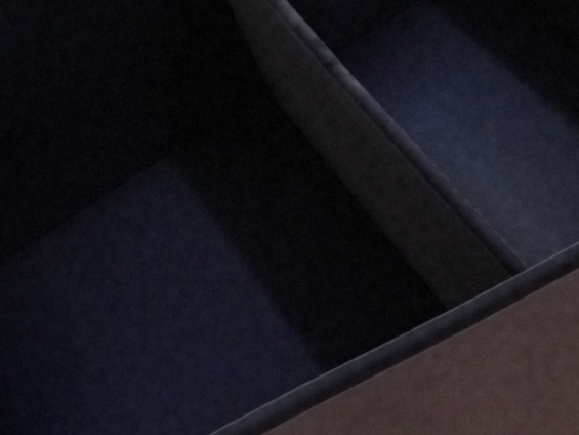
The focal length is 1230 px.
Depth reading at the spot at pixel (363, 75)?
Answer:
0.688 metres
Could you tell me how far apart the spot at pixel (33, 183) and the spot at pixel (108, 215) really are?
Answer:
0.048 metres
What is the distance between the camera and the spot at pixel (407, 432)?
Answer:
0.415 metres
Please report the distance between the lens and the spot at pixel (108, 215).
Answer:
0.684 metres
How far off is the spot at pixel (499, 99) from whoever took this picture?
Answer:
0.652 metres
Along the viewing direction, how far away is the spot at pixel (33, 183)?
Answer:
0.659 metres
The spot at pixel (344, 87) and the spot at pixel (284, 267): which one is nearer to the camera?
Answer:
the spot at pixel (344, 87)
